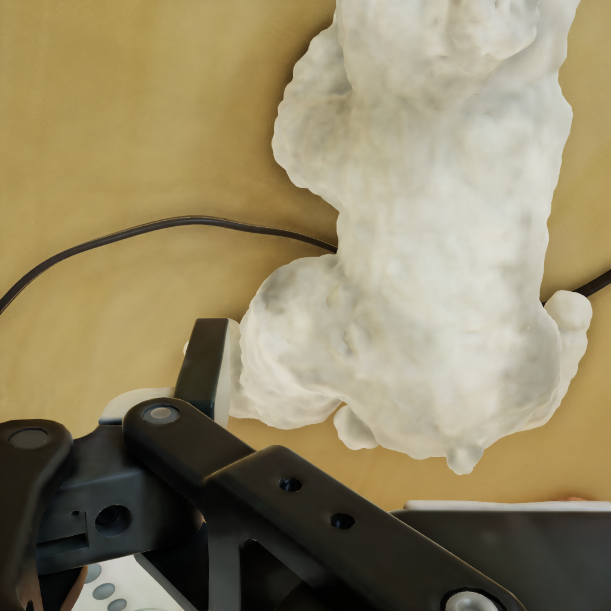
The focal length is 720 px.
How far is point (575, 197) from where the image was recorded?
0.270 metres

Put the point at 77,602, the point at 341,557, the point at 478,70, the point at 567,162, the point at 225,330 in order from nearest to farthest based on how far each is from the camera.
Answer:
the point at 341,557
the point at 225,330
the point at 478,70
the point at 567,162
the point at 77,602

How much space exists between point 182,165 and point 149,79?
3.1 cm

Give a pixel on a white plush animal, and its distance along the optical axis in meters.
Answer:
(443, 327), 0.196 meters

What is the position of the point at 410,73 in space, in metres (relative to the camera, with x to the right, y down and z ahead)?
(0.026, -0.057, 0.179)

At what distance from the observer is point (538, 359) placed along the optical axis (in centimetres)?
21.2

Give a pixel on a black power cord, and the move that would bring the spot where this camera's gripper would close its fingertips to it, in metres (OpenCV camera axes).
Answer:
(124, 234), offset (-0.083, -0.030, 0.058)

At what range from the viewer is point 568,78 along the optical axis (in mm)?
253

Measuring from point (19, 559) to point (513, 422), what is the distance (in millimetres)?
163

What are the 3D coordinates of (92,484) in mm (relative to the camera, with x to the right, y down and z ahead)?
(-31, 26, 105)

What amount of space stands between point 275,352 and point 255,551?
0.126 meters

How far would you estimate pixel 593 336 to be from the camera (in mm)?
292

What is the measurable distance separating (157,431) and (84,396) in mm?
192

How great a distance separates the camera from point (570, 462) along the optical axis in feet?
1.033

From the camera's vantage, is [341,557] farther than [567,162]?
No

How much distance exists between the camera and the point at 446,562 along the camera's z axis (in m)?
0.078

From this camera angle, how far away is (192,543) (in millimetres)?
117

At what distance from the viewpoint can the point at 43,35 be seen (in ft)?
0.775

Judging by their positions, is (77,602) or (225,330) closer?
(225,330)
